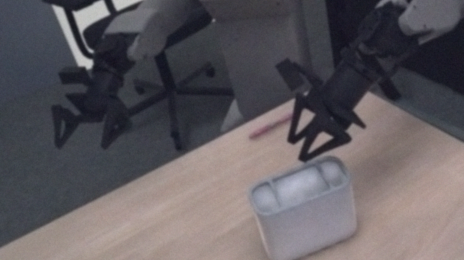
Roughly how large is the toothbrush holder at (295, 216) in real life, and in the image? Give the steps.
True size ~ 14.5 cm
Opposite edges: (259, 227), (352, 191)
Apparent size = sqrt((352 - 259)**2 + (227 - 191)**2) = 100 px
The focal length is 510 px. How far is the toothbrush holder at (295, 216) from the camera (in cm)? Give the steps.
Depth = focal length * true size / apparent size = 510 * 14.5 / 100 = 74.0 cm
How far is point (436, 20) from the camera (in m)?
0.730
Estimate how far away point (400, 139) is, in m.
0.980
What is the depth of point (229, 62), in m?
1.230
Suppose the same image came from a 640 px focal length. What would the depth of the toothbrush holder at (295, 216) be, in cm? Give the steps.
Depth = focal length * true size / apparent size = 640 * 14.5 / 100 = 92.8 cm
